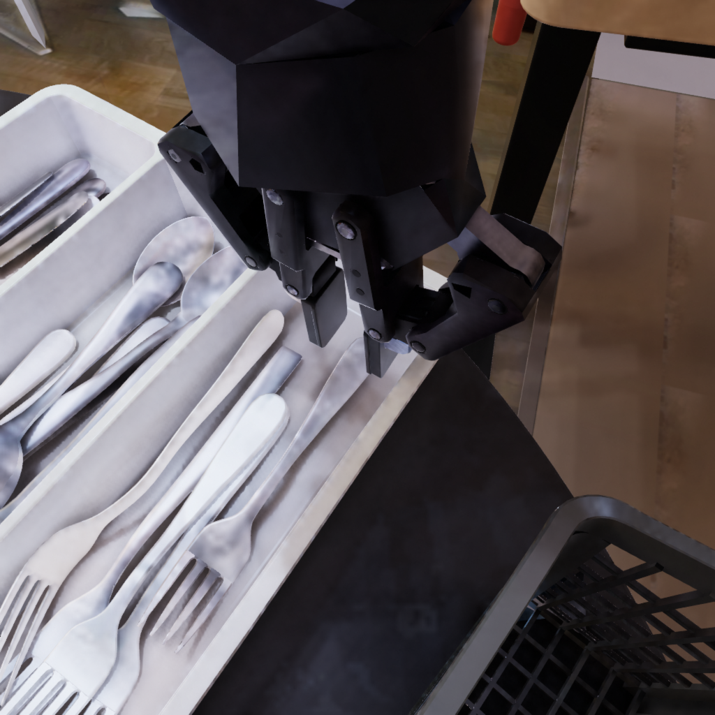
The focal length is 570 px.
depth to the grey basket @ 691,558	4.8 inches
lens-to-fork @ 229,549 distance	9.8 inches
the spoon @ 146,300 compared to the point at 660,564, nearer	the point at 660,564
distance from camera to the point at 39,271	11.1 inches
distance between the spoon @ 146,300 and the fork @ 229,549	5.5 inches
